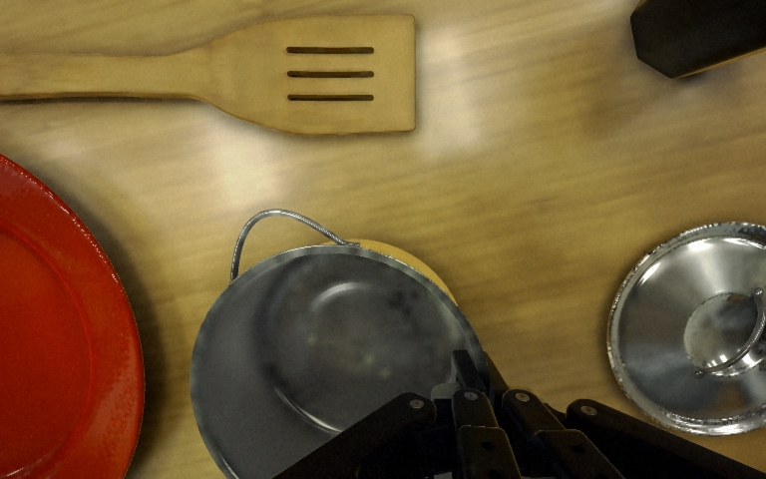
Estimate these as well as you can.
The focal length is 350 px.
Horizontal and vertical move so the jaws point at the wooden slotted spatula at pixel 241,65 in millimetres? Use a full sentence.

In the plane normal to the approach direction, the tool must move to align with the wooden slotted spatula at pixel 241,65 by 113 millimeters left and 146 millimeters up.

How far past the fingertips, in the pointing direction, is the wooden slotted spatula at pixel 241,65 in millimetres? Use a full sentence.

The forward distance from the fingertips along the gripper's axis to the wooden slotted spatula at pixel 241,65 is 31 millimeters.

